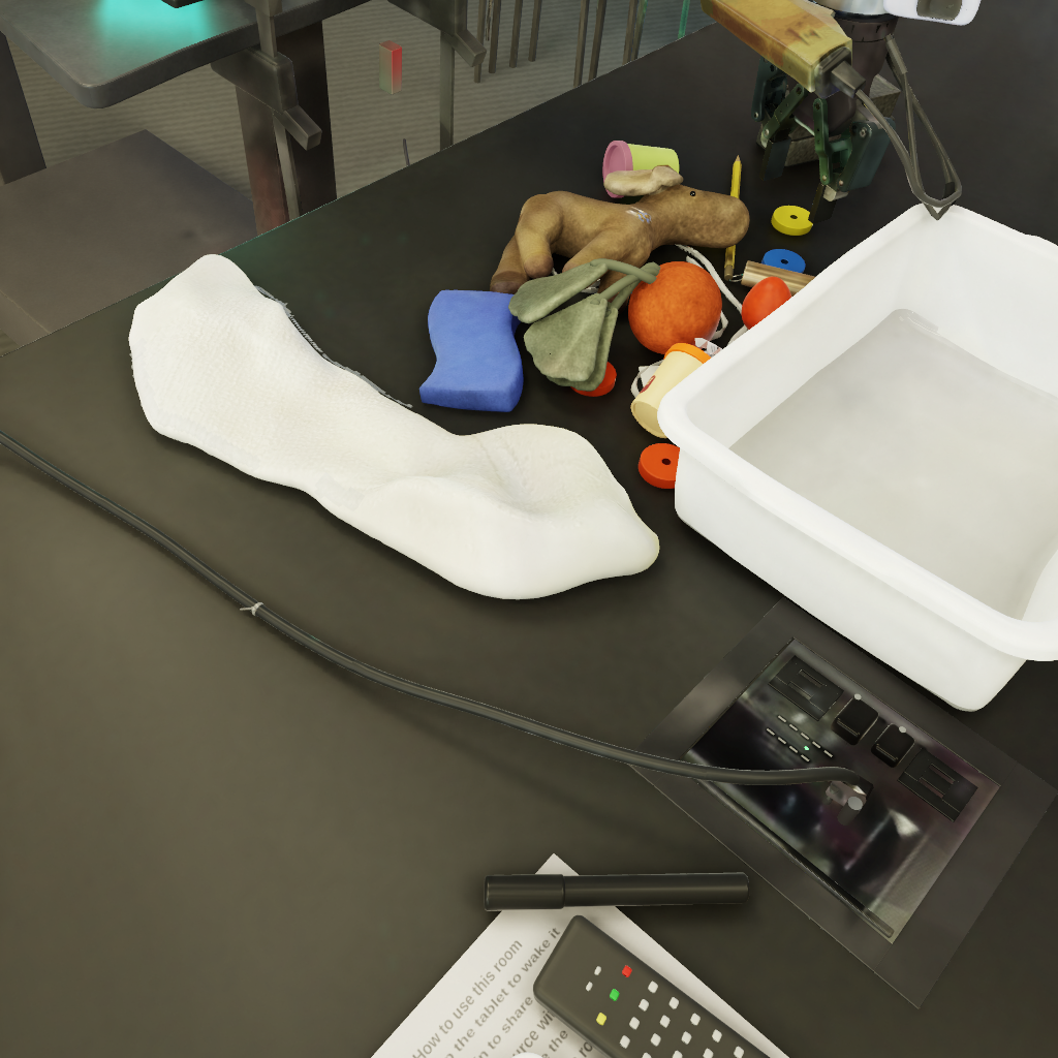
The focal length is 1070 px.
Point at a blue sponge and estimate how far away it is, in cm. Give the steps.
Location: (464, 369)
Endpoints: (432, 347), (519, 353)
Size in pixels = √((519 − 432)² + (353 − 347)²) = 87 px
True size ≈ 6.6 cm
Distance = focal length × true size / size in pixels = 1070 × 6.6 / 87 = 81.2 cm
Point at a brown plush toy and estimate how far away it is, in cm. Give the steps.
Location: (527, 251)
Endpoints: (507, 244), (734, 197)
Size in pixels = √((734 − 507)² + (244 − 197)²) = 232 px
True size ≈ 19.4 cm
Distance = focal length × true size / size in pixels = 1070 × 19.4 / 232 = 89.5 cm
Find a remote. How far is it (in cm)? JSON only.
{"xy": [619, 999], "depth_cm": 49.6}
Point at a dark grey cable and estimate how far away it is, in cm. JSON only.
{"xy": [265, 614], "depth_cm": 63.5}
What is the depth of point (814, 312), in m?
0.736
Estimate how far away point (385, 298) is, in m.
0.849
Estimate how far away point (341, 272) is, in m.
0.866
